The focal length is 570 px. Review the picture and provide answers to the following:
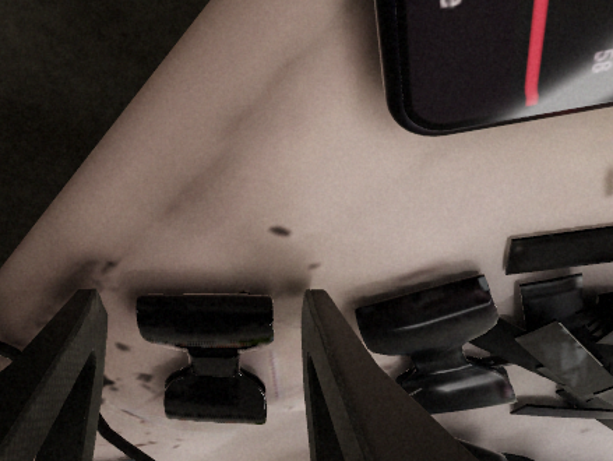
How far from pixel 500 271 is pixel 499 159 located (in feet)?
0.122

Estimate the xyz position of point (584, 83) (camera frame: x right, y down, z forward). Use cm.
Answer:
(4.1, -2.2, 9.3)

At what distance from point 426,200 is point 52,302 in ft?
0.314

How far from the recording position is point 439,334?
0.488 ft

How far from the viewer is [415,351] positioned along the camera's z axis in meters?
0.158

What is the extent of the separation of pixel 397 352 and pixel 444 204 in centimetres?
4.9

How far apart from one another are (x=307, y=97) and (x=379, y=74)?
13mm

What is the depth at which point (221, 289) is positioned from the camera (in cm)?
14.3

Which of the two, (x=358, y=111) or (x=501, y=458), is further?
(x=501, y=458)

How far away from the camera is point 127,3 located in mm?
781

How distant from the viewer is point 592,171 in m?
0.123

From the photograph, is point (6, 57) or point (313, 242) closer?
point (313, 242)

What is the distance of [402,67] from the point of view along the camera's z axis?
0.090 meters

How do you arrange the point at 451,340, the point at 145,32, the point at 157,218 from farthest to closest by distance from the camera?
the point at 145,32 → the point at 451,340 → the point at 157,218

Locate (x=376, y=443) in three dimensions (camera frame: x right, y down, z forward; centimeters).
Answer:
(1.0, 3.2, 8.6)

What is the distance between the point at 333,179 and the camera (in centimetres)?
11.8

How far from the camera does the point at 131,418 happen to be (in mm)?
193
